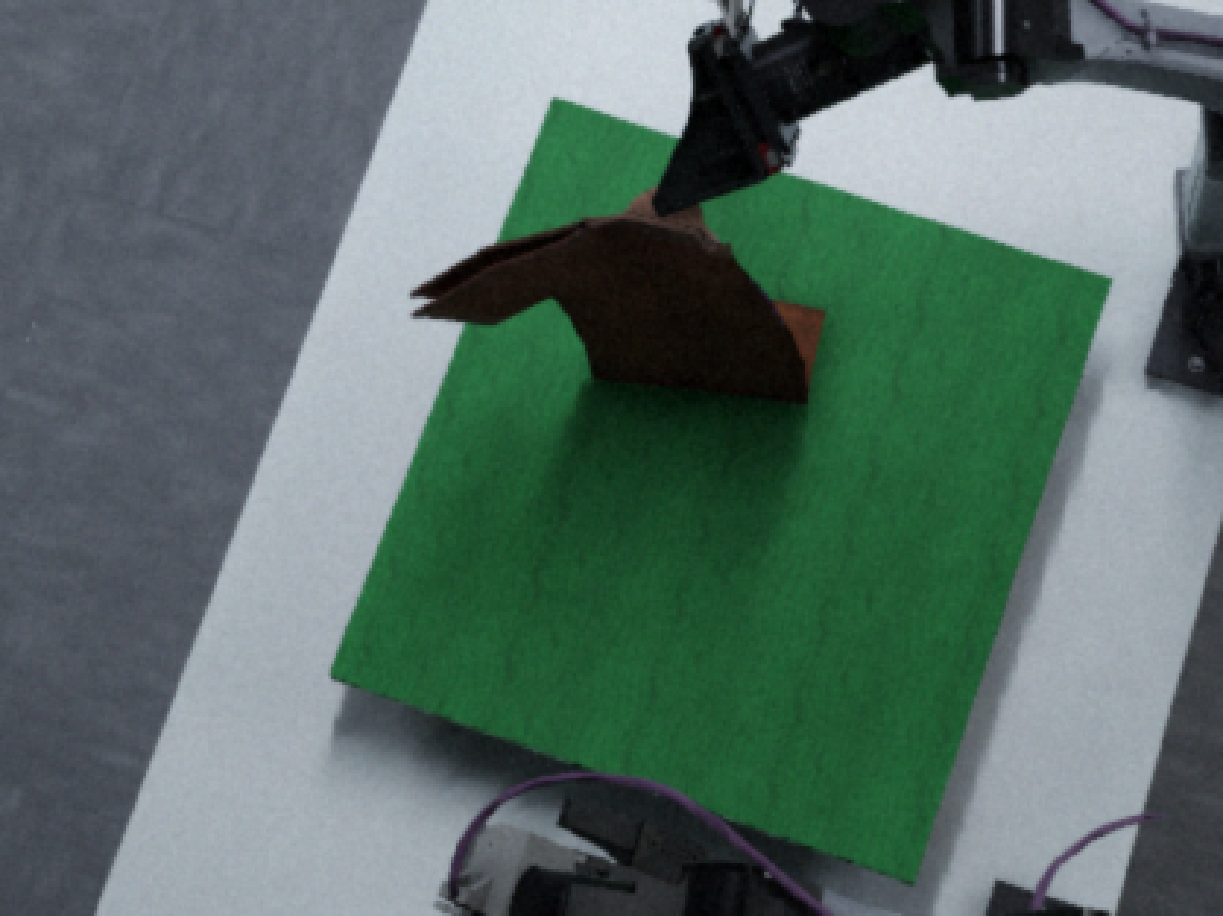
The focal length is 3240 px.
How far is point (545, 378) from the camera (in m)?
2.467
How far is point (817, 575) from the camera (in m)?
2.414
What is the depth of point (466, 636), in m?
2.409
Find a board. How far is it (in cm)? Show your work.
Position in the image: (800, 624)
Endpoints: (439, 391), (1012, 582)
Size in pixels = √((1012 - 439)² + (582 - 391)²) = 604 px
True size ≈ 45.5 cm
Distance from the camera = focal length · true size / size in pixels = 3240 · 45.5 / 604 = 244.1 cm
